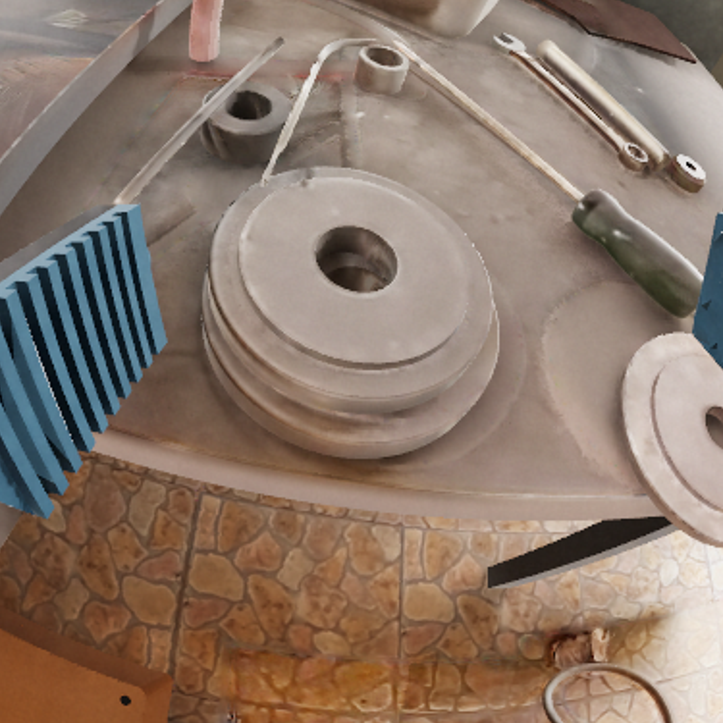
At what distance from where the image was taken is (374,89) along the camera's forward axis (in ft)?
0.877

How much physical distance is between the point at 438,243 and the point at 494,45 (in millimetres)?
268

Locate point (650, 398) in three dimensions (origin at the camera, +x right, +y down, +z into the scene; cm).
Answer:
(11.7, 2.0, 19.3)

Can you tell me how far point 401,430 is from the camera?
15.7 centimetres

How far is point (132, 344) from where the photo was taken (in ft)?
0.243

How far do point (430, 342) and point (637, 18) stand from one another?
574mm

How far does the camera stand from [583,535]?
60.9 cm

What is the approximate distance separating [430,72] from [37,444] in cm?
29.8

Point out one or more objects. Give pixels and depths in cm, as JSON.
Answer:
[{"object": "grey flange", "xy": [367, 218], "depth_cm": 17.8}, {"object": "thin rod", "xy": [160, 160], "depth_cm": 17.7}]

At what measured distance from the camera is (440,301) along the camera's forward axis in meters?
0.167

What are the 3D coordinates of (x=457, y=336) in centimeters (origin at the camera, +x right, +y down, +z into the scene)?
(3.1, -0.8, 16.5)

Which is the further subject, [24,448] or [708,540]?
[708,540]

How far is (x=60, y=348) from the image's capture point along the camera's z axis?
0.059m

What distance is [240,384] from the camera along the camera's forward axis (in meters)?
0.153

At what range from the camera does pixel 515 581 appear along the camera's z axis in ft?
2.530

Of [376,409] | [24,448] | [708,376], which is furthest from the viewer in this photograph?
[708,376]

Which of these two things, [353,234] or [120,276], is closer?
[120,276]

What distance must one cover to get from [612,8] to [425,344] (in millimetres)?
556
